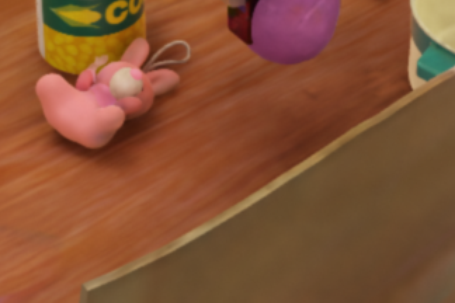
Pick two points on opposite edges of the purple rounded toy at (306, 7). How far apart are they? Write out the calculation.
Real size: about 4.6 cm
Edges: (258, 0), (339, 13)
Size in the image = sqrt((339 - 258)^2 + (13 - 0)^2) = 82 px
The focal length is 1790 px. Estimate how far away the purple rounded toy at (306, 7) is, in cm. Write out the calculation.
Depth = focal length * real size / size in the image = 1790 * 4.6 / 82 = 100.4 cm
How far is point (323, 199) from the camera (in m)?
0.761
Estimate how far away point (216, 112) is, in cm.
101.6
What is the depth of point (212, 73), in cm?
104.6
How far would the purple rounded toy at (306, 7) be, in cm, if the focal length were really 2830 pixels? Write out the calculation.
Depth = focal length * real size / size in the image = 2830 * 4.6 / 82 = 158.8 cm
